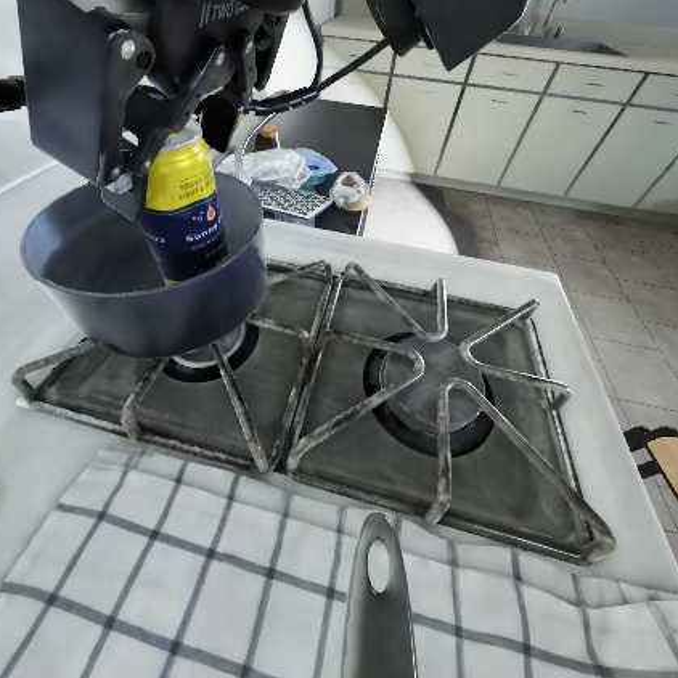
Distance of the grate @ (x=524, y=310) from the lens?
12.5 in.
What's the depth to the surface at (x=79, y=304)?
7.1 in.
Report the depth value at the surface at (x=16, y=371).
9.1 in.
